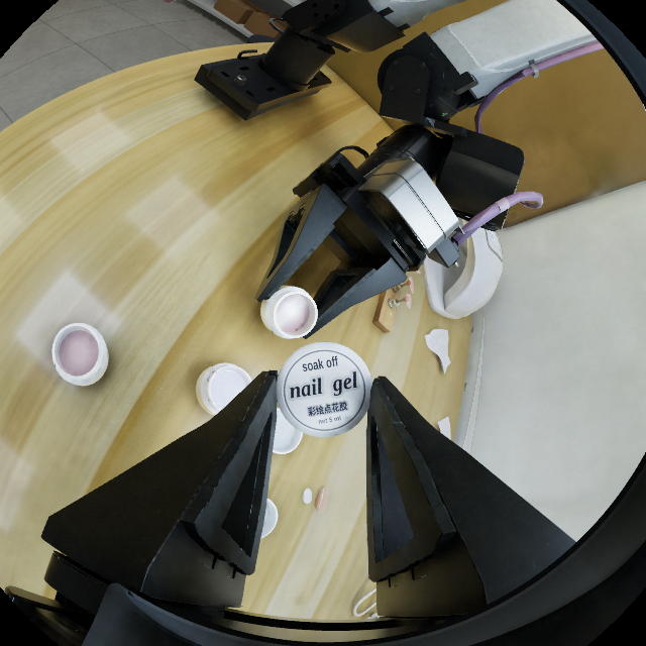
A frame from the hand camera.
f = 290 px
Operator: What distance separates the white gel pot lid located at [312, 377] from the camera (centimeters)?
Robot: 9.5 centimeters
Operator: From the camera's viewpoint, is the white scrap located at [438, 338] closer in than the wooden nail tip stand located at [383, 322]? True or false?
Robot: False
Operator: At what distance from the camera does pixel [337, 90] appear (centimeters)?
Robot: 40.2 centimeters
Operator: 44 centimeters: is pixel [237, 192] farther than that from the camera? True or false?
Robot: False
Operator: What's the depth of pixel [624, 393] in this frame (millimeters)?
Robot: 190 millimeters
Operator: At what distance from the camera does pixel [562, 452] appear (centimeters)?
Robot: 22.0 centimeters
